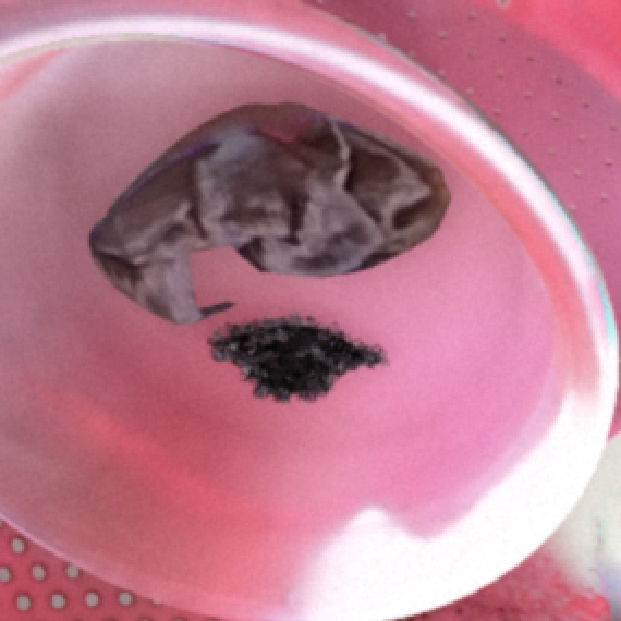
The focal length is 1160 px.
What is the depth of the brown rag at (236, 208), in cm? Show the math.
Physical size ≈ 16.5 cm
Edge pixels: (91, 254), (418, 151)
Size in pixels = √((418 - 91)² + (254 - 151)²) = 343 px
Distance from the camera = focal length · physical size / size in pixels = 1160 · 16.5 / 343 = 55.8 cm
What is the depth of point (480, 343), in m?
0.596
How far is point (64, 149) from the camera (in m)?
0.555
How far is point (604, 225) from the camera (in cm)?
53.9
